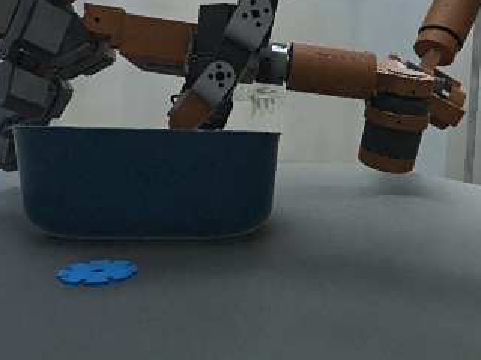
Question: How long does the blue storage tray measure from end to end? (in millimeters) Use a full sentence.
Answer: Judging from the image, the blue storage tray is about 141 millimeters long.

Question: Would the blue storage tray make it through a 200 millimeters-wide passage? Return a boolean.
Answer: True

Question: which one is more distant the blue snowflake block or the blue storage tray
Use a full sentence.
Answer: Between the blue snowflake block and the blue storage tray, the one lying at greater depth is the blue storage tray.

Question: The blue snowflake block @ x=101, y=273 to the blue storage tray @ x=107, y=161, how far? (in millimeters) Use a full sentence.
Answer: The actual distance between the blue snowflake block @ x=101, y=273 and the blue storage tray @ x=107, y=161 is close to 73 millimeters.

